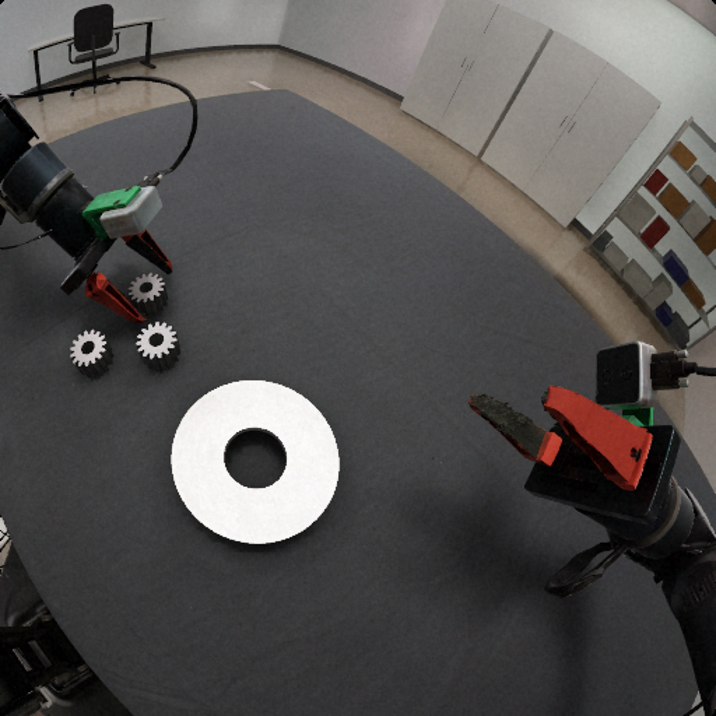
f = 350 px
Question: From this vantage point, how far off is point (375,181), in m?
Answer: 0.593 m

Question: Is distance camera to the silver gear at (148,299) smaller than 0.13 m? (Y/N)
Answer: N

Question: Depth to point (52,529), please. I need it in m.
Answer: 0.192 m

